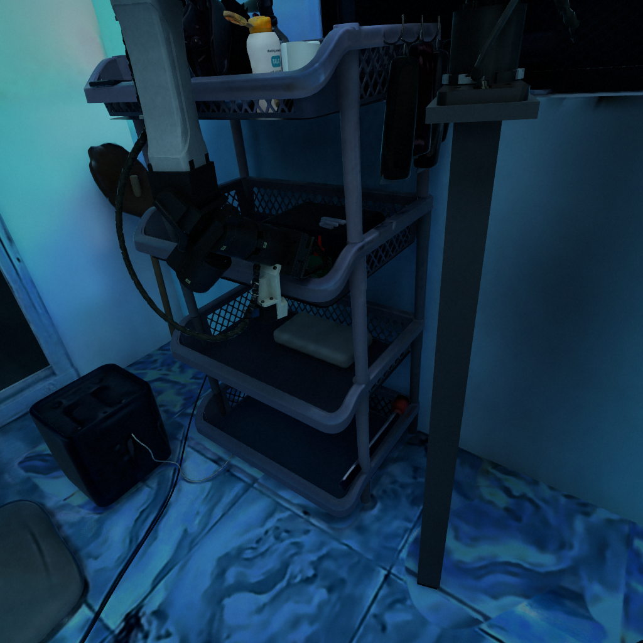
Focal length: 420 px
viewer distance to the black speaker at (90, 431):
94.9 centimeters
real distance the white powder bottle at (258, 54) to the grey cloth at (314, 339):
64.9 centimeters
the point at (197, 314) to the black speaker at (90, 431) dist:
36.6 centimeters
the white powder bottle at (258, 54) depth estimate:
55.6 centimeters
